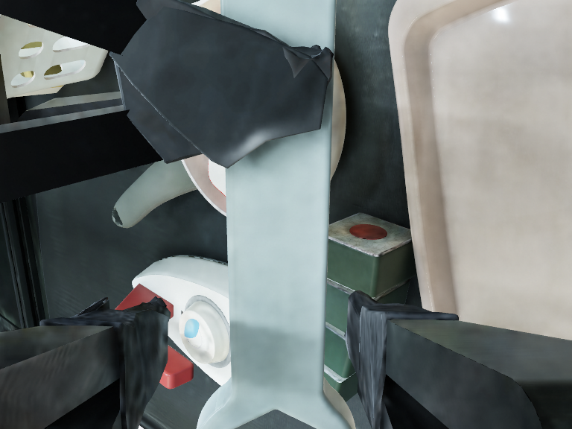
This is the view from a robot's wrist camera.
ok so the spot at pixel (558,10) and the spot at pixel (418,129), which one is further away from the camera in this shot The spot at pixel (418,129) is the more distant one.
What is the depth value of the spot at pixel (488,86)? Close to 231 millimeters.
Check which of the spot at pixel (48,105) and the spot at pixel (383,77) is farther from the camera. The spot at pixel (383,77) is further away.
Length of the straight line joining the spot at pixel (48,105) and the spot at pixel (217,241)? 260 millimeters or so.
